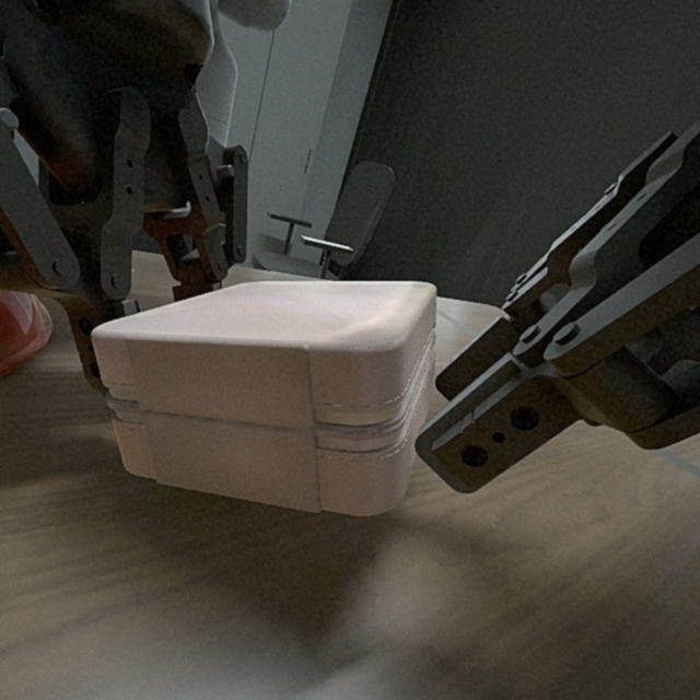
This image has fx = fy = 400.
The segment joining the pale pink box seen at [305, 391] and pixel [270, 646] has a length of 7.4 centimetres.
Going straight from pixel [89, 415] to pixel [567, 673] covers 20.1 centimetres.
Of the two, pixel [36, 454] and the pale pink box seen at [305, 391], the farther is pixel [36, 454].
Depth-wise, of pixel [72, 444] and pixel [567, 673], the nearer is pixel [567, 673].
From where the picture was taken, pixel [101, 247] is about 13.0 centimetres away.
